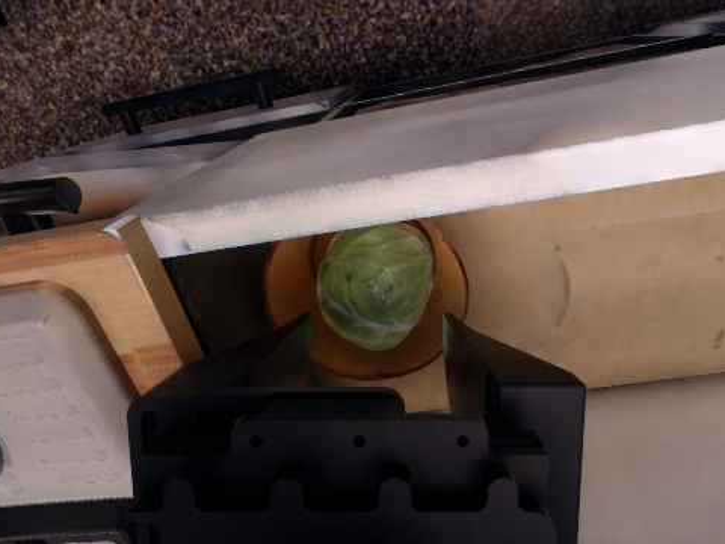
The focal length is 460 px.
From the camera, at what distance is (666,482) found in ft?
0.63

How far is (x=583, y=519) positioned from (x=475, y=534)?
0.450ft

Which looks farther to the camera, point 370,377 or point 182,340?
point 370,377

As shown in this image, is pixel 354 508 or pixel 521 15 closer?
pixel 354 508

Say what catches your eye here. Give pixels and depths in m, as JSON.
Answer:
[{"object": "green lettuce", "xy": [396, 272], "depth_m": 0.179}]

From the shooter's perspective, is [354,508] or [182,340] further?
[182,340]

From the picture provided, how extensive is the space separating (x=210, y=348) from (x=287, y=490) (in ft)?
0.28

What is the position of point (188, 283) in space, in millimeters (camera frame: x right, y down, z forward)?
(-56, 4, 153)

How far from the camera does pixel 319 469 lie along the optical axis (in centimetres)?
9.1

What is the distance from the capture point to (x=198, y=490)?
0.09 m

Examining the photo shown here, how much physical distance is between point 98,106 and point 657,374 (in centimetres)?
72.8

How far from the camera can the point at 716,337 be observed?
224mm

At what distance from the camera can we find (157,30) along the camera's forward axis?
0.60 meters

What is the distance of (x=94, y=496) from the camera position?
162mm

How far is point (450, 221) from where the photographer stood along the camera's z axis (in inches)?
8.27

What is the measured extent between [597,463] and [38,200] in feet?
0.88

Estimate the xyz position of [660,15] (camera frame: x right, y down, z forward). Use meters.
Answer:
(0.351, -0.301, 0.517)

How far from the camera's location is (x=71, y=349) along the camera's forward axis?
13.5 centimetres
